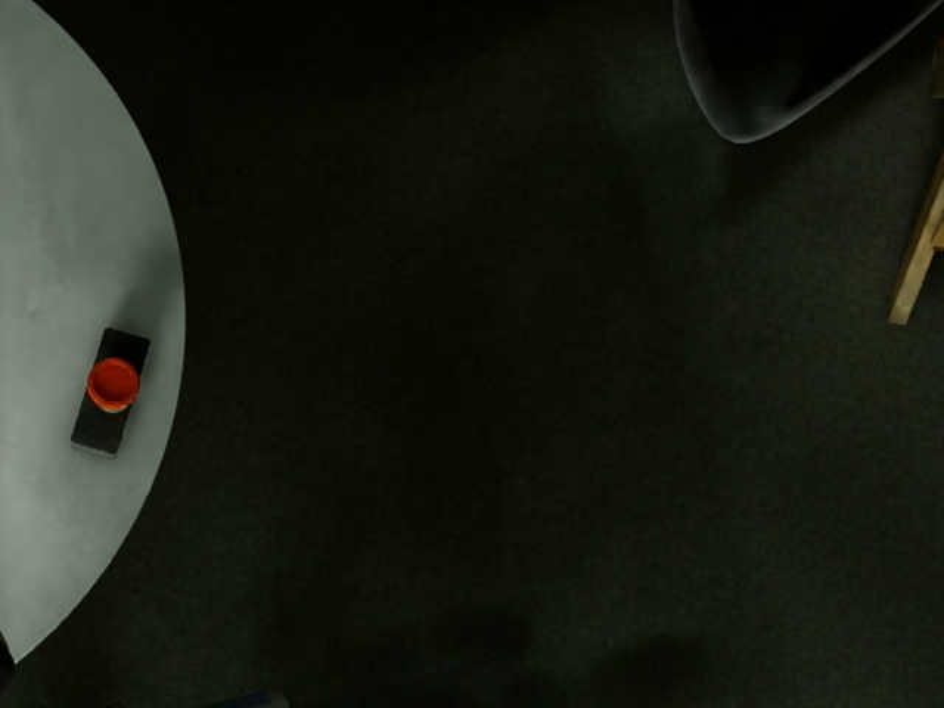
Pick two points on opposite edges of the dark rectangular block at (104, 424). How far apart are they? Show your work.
True span ≈ 4.9 cm
Opposite edges: (78, 417), (125, 431)
Span in pixels = √((125 − 78)² + (431 − 417)²) = 49 px
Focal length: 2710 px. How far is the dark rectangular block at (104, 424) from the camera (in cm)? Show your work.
Distance = focal length × true span ÷ span in pixels = 2710 × 4.9 ÷ 49 = 271.0 cm
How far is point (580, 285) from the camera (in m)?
4.00
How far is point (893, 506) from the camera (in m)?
3.98
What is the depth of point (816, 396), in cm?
400.8
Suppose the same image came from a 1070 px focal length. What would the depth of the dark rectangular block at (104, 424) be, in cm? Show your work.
Distance = focal length × true span ÷ span in pixels = 1070 × 4.9 ÷ 49 = 107.0 cm
